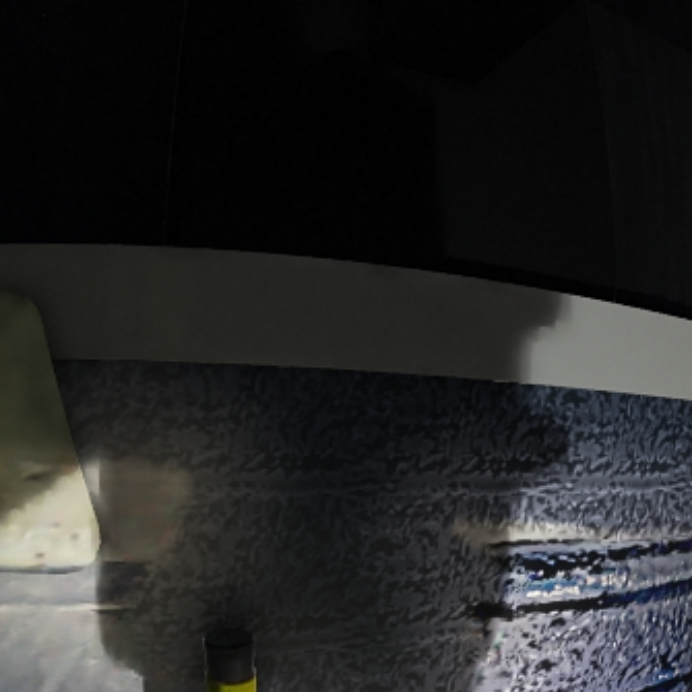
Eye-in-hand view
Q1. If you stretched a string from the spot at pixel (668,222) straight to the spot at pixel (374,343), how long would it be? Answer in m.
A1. approx. 1.291m

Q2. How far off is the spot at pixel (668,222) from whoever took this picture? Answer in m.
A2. approx. 1.227m

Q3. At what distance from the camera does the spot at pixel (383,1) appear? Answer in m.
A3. approx. 0.640m

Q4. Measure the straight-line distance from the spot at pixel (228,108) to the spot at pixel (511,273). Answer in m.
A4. approx. 0.373m

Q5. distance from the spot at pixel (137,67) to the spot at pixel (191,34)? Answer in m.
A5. approx. 0.343m

